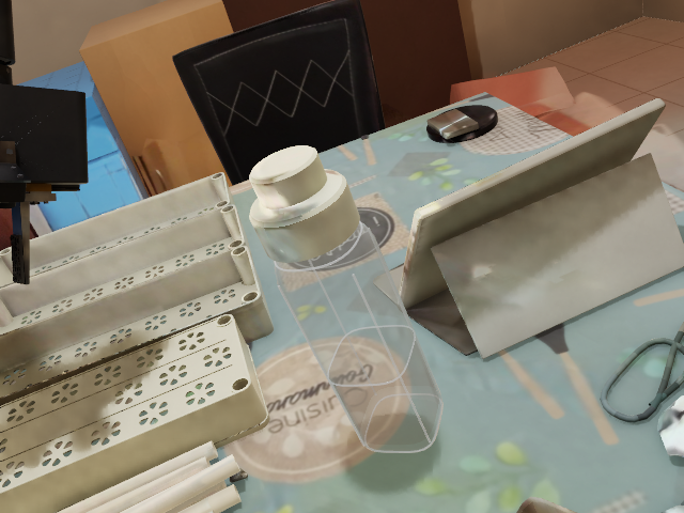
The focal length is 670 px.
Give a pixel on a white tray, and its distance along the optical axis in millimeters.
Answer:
(129, 257), 920 millimeters

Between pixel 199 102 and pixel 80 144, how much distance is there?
87.0 cm

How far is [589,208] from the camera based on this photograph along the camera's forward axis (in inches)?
23.81

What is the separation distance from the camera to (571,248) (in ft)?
1.982

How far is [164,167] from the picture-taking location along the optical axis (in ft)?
6.520

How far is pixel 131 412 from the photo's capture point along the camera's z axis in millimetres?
601

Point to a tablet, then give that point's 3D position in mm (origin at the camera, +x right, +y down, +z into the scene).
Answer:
[543, 234], at (181, -20, 598)

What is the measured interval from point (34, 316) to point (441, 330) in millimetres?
575

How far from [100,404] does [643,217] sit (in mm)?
534

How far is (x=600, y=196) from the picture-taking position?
606 mm

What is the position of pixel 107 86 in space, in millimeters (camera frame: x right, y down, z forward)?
(-649, -472, 1842)

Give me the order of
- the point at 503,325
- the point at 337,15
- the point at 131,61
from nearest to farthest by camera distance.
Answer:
the point at 503,325
the point at 337,15
the point at 131,61

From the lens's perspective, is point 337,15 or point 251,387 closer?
point 251,387

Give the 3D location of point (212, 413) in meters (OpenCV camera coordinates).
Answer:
(-0.114, 0.137, 0.583)

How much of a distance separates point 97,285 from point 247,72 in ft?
2.101

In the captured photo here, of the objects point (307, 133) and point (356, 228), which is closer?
point (356, 228)

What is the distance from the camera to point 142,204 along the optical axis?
1.029 m

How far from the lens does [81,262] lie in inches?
35.71

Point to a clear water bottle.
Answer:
[385,375]

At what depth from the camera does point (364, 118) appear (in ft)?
4.650
